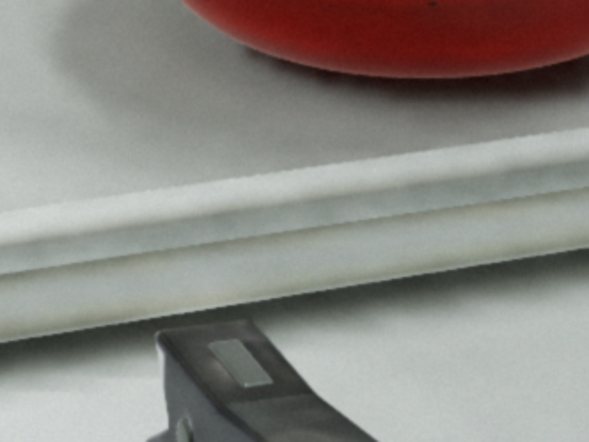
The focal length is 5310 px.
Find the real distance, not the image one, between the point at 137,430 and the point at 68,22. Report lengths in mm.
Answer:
201 mm
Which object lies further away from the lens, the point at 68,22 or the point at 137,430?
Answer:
The point at 68,22
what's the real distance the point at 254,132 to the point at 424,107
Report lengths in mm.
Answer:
37 mm
